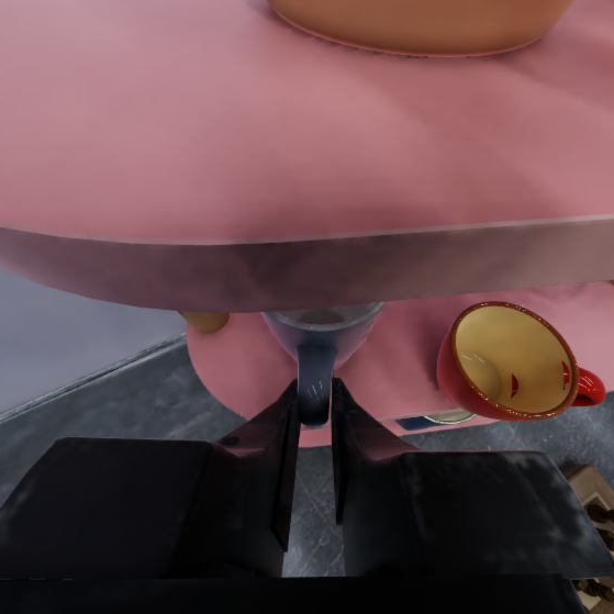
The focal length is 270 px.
Input: quick check: the red cup left or right of the tool tip
Output: right
Input: Give me the depth of the red cup. (in mm) Number only.
Output: 169
